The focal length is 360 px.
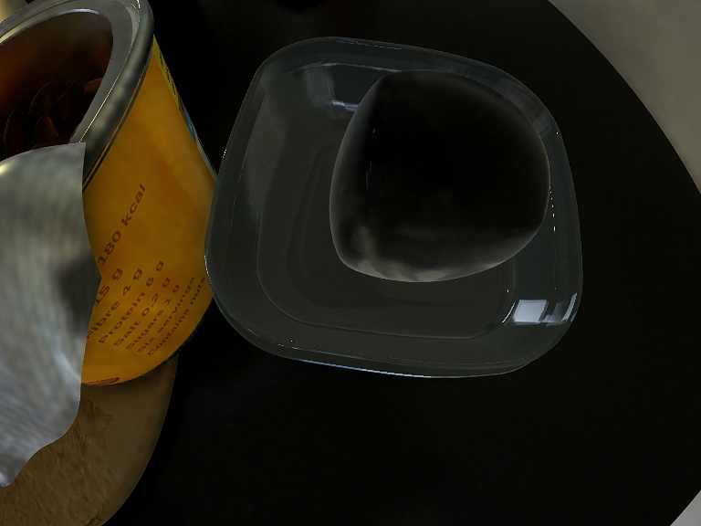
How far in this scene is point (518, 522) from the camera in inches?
3.24

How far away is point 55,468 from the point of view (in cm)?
7.1

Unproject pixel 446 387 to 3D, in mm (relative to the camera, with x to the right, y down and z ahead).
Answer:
(27, 35, 96)

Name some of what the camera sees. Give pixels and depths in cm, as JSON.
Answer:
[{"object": "almond", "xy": [68, 124], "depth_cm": 7.1}]

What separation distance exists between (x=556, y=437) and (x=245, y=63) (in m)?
0.18

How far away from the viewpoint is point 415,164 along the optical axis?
5.6cm

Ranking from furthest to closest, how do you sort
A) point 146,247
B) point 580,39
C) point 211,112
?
point 580,39 → point 211,112 → point 146,247

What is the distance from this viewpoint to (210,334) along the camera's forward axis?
9.8 cm

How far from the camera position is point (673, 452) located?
8.8 cm

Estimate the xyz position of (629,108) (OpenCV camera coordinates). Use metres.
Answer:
(0.151, -0.084, 0.142)

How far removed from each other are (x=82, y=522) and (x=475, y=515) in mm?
118

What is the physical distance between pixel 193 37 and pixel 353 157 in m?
0.14

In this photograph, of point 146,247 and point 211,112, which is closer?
point 146,247

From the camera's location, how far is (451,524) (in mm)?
83

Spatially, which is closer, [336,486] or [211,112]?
[336,486]

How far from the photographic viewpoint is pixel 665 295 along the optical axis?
108 mm

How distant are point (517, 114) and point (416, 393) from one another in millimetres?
75

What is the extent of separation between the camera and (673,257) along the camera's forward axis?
11.4 centimetres
